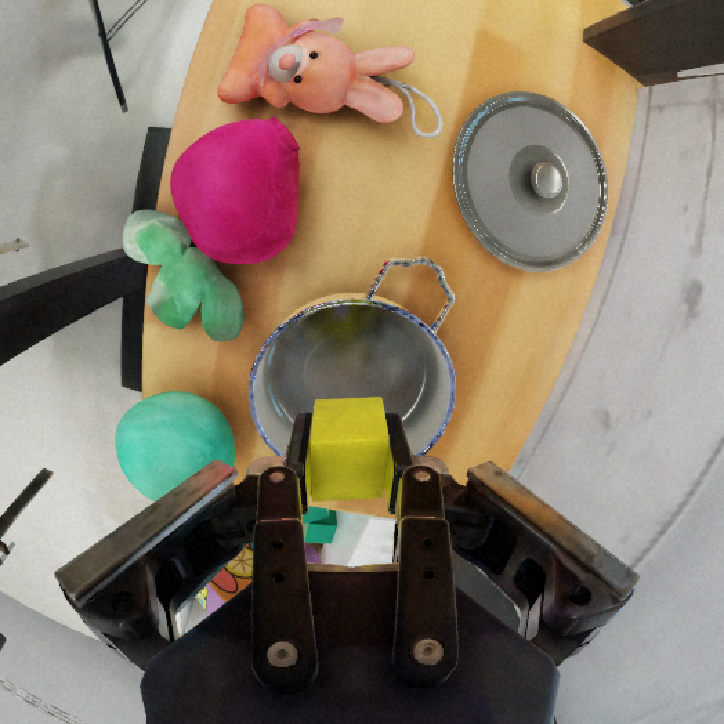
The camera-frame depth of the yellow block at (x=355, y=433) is 12.5 centimetres.
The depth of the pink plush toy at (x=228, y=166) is 11.4 centimetres.
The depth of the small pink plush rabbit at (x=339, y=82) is 12.0 centimetres.
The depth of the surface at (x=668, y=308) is 13.5 centimetres.
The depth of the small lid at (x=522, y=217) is 16.8 centimetres.
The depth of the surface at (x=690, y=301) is 12.2 centimetres.
